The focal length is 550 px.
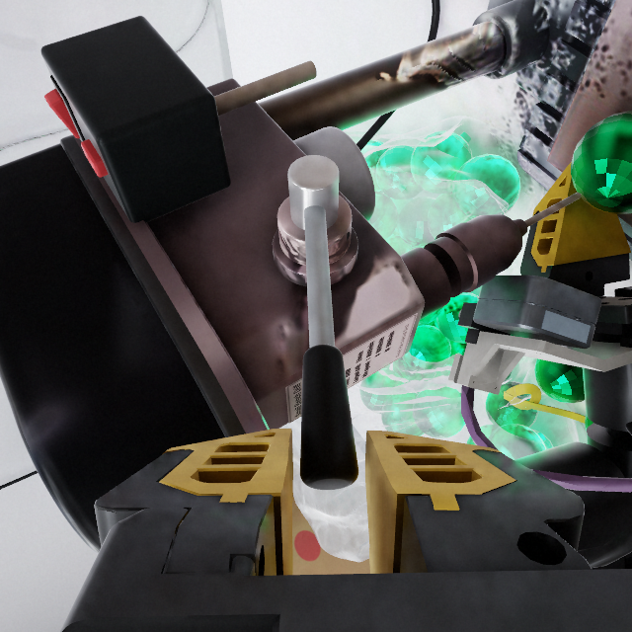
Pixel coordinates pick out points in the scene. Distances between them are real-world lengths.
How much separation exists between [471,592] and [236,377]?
124 mm

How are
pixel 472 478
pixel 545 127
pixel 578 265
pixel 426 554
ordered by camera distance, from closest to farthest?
1. pixel 426 554
2. pixel 472 478
3. pixel 578 265
4. pixel 545 127

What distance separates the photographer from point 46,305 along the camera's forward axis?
7.45 inches

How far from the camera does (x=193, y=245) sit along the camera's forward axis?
8.66 inches

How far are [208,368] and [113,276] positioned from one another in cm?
5.4

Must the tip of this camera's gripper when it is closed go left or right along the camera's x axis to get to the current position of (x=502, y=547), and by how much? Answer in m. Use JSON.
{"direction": "right", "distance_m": 0.020}

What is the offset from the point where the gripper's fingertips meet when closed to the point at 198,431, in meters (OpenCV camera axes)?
(-0.040, -0.001, 0.027)

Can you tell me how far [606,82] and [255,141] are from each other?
198mm

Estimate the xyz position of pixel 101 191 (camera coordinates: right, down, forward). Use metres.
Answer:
(-0.085, -0.049, 0.217)

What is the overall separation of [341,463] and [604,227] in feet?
0.850

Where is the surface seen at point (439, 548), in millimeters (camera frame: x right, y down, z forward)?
(16, 30, 70)

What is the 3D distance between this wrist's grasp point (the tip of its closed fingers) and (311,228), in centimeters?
7.3

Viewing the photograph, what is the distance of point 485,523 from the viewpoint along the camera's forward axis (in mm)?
74

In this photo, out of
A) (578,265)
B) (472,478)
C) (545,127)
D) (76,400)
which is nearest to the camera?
(472,478)

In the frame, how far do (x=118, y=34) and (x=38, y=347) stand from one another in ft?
0.399

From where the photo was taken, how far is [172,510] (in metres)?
0.074

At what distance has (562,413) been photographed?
0.482m

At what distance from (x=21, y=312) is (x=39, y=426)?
0.044m

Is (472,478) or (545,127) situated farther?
(545,127)

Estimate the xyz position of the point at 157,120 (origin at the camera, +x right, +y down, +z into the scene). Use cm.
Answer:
(-5.2, -6.4, 18.2)

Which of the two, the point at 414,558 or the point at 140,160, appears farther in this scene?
the point at 140,160

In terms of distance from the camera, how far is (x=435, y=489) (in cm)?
8.3

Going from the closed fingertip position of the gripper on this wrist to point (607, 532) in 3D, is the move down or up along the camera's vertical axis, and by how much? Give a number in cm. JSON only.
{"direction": "down", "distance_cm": 6.5}

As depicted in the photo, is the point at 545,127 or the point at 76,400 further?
the point at 545,127

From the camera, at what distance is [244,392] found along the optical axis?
0.570 feet

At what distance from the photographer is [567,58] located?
0.328 m

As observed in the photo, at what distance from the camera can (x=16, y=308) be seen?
0.620 ft
